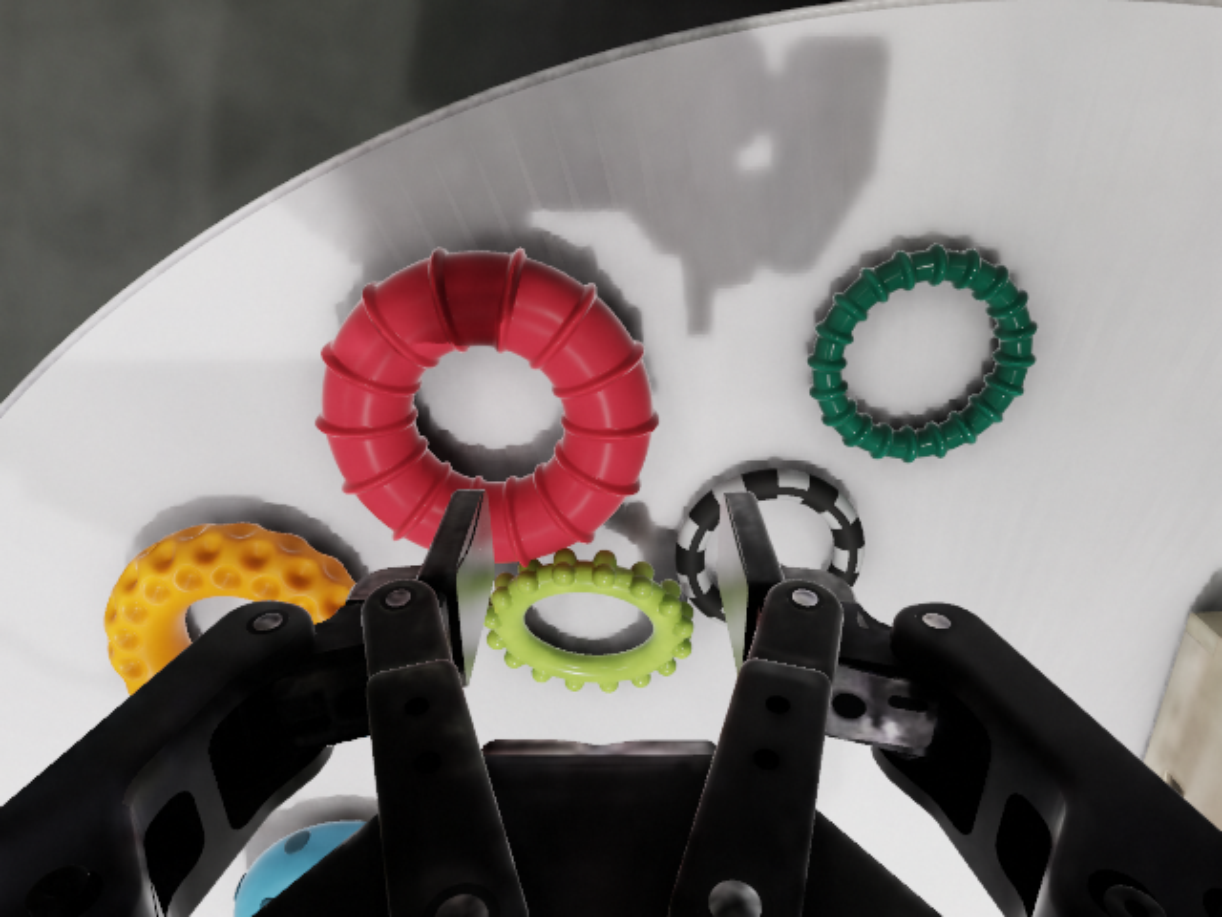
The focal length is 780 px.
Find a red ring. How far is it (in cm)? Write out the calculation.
Location: (422, 488)
Edges: (324, 369), (650, 434)
Span in the image = sqrt((650 - 324)^2 + (434 - 369)^2) = 332 px
True span: about 8.8 cm
Depth = focal length * true span / span in the image = 780 * 8.8 / 332 = 20.7 cm
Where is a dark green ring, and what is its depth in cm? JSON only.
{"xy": [907, 446], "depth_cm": 22.9}
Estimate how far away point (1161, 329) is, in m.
0.226
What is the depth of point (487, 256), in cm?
20.0
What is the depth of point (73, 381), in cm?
23.3
